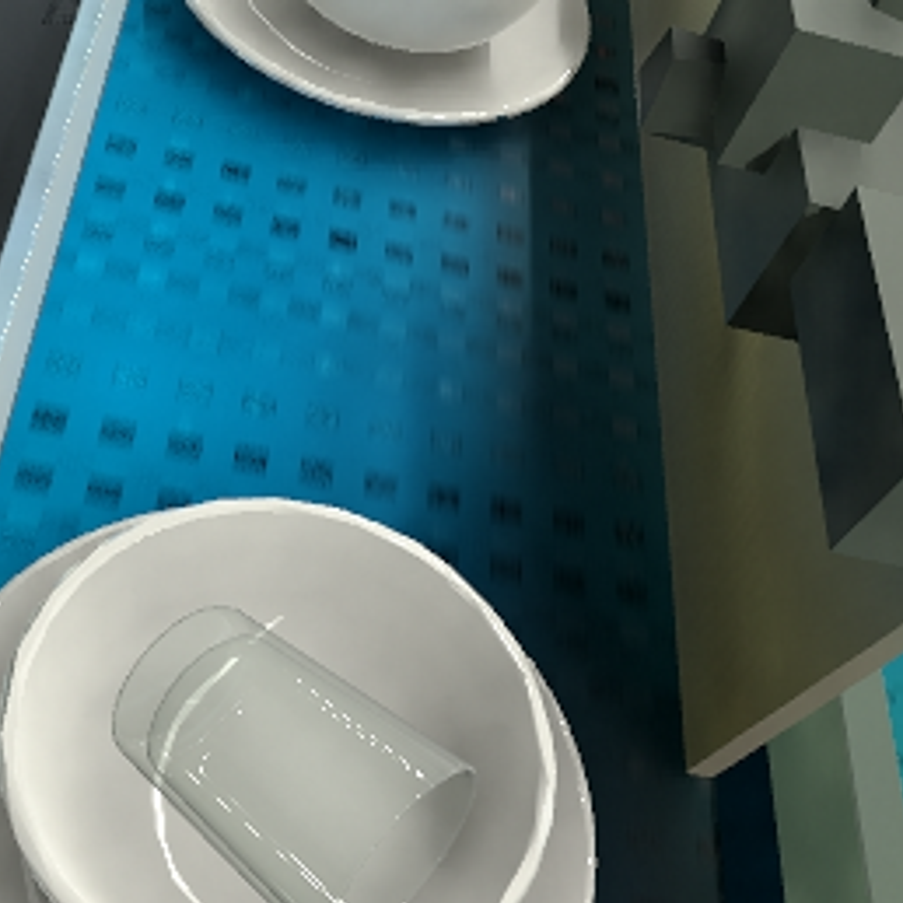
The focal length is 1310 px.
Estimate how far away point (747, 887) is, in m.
0.373
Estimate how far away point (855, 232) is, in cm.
26.6
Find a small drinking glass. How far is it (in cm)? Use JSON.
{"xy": [274, 803], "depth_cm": 25.1}
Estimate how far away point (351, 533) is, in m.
0.298
